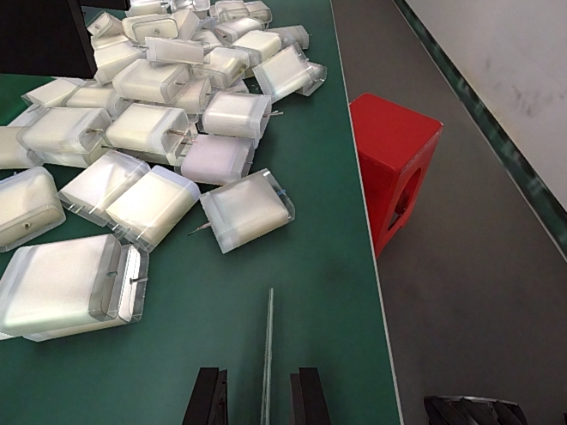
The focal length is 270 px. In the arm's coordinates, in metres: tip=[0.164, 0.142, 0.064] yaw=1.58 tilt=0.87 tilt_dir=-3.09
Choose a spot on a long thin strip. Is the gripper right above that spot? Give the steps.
Long thin strip: pixel (264, 402)
Going straight down, the gripper lands at: (263, 407)
Offset right in the picture ≈ 0.001 m
Offset up in the picture ≈ 0.002 m
Picture right, in the arm's axes = (cos(yaw), sin(yaw)) = (cos(1.58), sin(1.58)) = (-0.009, 1.000)
Picture up, in the arm's axes = (-sin(yaw), cos(yaw)) = (-1.000, -0.009)
Move = offset right * picture right + offset up * picture up = 0.001 * (-0.009, 1.000) + 0.002 * (-1.000, -0.009) = (-0.002, 0.001) m
Target = tip + move = (0.164, 0.142) + (-0.002, 0.001) = (0.162, 0.143) m
Distance to move = sqrt((-0.002)^2 + 0.001^2) = 0.002 m
Lined up (within 0.02 m)? 0.002 < 0.02, so yes
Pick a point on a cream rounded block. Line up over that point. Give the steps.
Cream rounded block: pixel (153, 193)
Going straight down, the gripper lands at: (263, 407)
Offset right in the picture ≈ -0.073 m
Offset up in the picture ≈ 0.109 m
Picture right, in the arm's axes = (cos(yaw), sin(yaw)) = (cos(1.58), sin(1.58)) = (-0.009, 1.000)
Picture up, in the arm's axes = (-sin(yaw), cos(yaw)) = (-1.000, -0.009)
Move = offset right * picture right + offset up * picture up = -0.073 * (-0.009, 1.000) + 0.109 * (-1.000, -0.009) = (-0.108, -0.074) m
Target = tip + move = (0.164, 0.142) + (-0.108, -0.074) = (0.056, 0.068) m
Distance to move = sqrt((-0.108)^2 + (-0.074)^2) = 0.131 m
Lined up before the move (within 0.02 m)? 0.131 >= 0.02, so no
